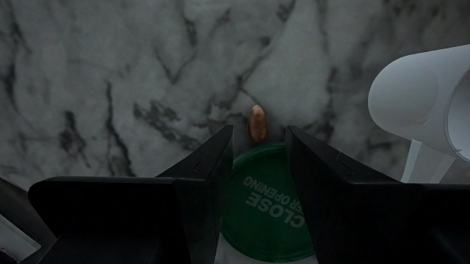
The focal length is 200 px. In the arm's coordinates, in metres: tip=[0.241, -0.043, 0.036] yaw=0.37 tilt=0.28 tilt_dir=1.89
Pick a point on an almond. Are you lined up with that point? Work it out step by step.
Almond: at (255, 123)
Spot straight below the gripper: (258, 130)
Error right in the picture ≈ -0.002 m
Error up in the picture ≈ 0.004 m
Picture right, in the arm's axes = (cos(yaw), sin(yaw)) = (cos(0.37), sin(0.37)) = (0.932, 0.362)
Picture up, in the arm's axes = (-sin(yaw), cos(yaw)) = (-0.362, 0.932)
Move = error right × picture right + error up × picture up = -0.002 × (0.932, 0.362) + 0.004 × (-0.362, 0.932) = (-0.003, 0.003) m
Goal = tip + move = (0.241, -0.043) + (-0.003, 0.003) = (0.238, -0.040) m
Length of the move = √((-0.003)² + 0.003²) = 0.004 m
Lined up (within 0.02 m)? 0.004 < 0.02, so yes
